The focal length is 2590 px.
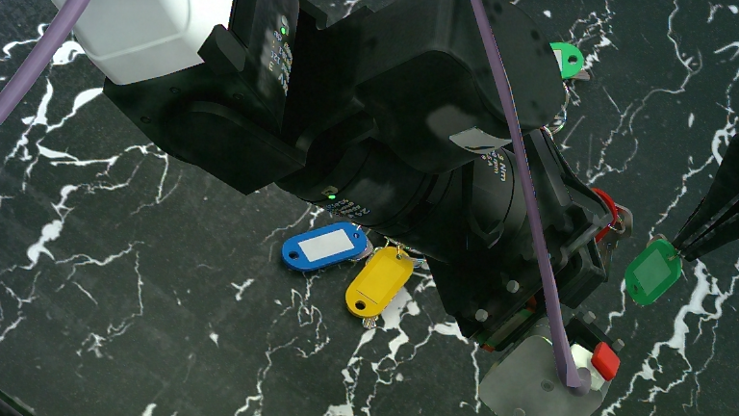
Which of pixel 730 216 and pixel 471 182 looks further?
pixel 730 216

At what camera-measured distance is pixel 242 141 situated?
1029 millimetres

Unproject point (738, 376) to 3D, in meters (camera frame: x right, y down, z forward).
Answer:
(0.200, 0.091, 1.404)

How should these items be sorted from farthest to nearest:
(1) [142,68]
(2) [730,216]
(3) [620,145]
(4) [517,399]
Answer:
(3) [620,145], (2) [730,216], (4) [517,399], (1) [142,68]

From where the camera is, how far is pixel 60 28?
2.916 ft

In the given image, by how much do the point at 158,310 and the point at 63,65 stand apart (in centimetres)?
15.0

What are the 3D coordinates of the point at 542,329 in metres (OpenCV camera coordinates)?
(0.072, 0.051, 1.084)

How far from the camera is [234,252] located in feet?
4.380

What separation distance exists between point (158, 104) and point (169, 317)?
29.2 centimetres

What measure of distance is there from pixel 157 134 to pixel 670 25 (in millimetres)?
553

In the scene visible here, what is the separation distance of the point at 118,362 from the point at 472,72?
0.337 m

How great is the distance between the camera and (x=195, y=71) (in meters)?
1.007

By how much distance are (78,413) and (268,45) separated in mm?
294

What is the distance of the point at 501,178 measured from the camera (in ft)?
3.645

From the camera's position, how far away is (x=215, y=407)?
128.2cm

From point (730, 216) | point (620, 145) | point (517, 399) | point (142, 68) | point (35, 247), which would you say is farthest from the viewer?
point (620, 145)

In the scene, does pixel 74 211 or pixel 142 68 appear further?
pixel 74 211

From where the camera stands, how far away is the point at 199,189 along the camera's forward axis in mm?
1349

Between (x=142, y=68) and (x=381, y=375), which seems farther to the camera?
(x=381, y=375)

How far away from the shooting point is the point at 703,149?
148.2 cm

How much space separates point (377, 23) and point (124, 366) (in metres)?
0.307

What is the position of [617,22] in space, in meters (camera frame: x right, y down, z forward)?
(0.144, -0.108, 1.511)

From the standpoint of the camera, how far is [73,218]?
1.313m
